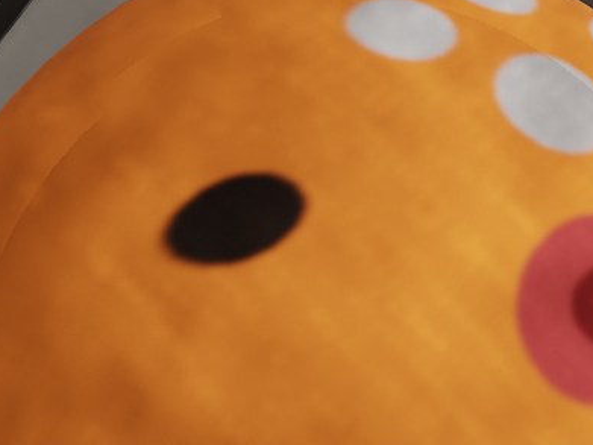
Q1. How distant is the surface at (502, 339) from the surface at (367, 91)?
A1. 1.4 in

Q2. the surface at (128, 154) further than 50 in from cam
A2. no

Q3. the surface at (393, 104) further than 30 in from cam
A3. no

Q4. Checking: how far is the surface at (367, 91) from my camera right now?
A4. 20.9 in

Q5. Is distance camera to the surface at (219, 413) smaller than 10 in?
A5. no

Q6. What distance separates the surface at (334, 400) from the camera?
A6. 20.4 in

